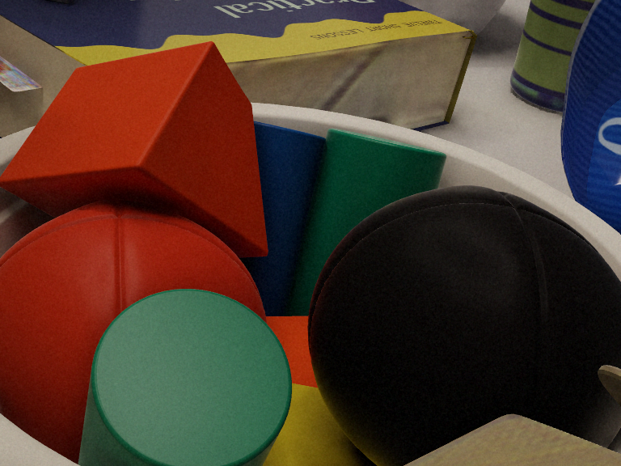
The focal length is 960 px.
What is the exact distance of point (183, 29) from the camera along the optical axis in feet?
1.14

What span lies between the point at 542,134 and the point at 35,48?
0.23 meters

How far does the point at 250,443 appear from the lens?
0.13 metres

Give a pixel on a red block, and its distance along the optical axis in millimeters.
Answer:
(103,134), 193 millimeters

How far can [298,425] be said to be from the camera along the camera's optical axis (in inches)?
7.05

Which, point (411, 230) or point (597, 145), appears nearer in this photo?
point (411, 230)

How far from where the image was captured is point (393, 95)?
39.4cm

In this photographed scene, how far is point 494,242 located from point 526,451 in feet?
0.12

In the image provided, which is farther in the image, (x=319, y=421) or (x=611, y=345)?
(x=319, y=421)

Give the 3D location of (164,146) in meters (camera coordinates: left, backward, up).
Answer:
(0.028, -0.187, 0.017)

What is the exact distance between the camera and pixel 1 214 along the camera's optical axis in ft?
0.67

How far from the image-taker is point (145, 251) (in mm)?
179

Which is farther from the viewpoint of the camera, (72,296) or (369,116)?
(369,116)

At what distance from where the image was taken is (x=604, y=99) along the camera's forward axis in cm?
26.3

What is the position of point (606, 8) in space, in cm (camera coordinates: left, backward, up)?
(-8.2, -26.6, 6.2)

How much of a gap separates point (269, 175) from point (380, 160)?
26 mm

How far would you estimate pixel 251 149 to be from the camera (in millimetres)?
212
